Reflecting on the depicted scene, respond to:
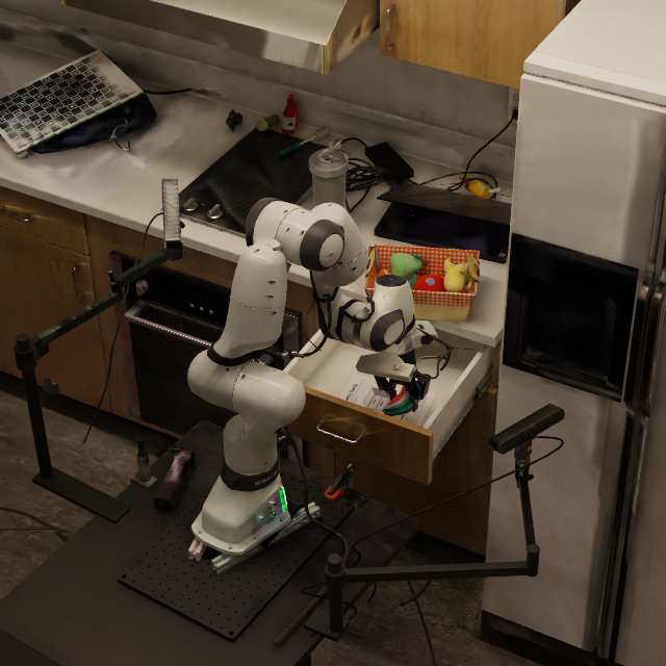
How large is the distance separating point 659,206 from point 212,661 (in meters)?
1.258

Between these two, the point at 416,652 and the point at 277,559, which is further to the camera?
the point at 416,652

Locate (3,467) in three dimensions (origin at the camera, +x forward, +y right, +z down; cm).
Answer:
(461.0, -97.8, 40.0)

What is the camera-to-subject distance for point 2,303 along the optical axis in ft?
15.023

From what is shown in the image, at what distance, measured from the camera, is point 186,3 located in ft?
11.837

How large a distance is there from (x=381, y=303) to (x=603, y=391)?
1.698ft

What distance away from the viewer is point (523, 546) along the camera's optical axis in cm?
377.0

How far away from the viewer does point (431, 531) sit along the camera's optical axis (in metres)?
4.204

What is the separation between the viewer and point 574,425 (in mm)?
3467

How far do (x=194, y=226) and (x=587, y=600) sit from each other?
1372 mm

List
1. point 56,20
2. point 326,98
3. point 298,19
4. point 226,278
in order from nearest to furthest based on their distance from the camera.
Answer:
point 298,19 < point 226,278 < point 326,98 < point 56,20

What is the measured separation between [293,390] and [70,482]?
68.5 cm

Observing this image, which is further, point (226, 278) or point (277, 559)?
point (226, 278)

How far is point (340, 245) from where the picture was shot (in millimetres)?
3043

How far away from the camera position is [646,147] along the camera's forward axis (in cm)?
297.7

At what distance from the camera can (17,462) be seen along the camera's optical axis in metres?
4.627

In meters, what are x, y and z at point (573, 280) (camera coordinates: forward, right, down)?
(3.239, 0.503, -0.110)

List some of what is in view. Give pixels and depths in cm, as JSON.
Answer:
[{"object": "green fruit plush", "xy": [399, 269], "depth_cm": 372.8}, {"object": "watermelon", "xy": [391, 408], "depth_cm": 356.2}, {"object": "calibration board", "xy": [25, 106], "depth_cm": 443.7}]
